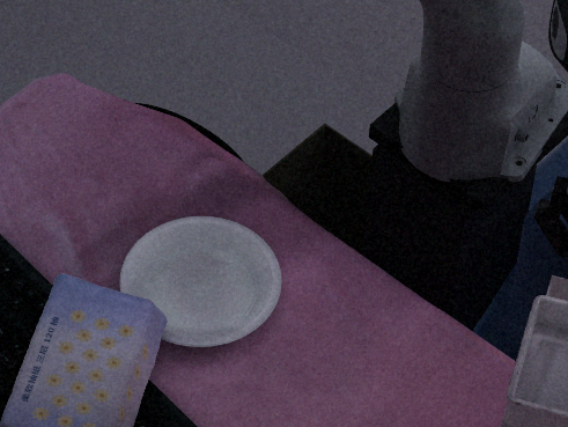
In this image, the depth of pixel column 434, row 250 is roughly 9.4 ft.
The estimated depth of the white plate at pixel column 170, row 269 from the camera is 8.9 ft.
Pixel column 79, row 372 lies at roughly 8.3 ft from the camera.
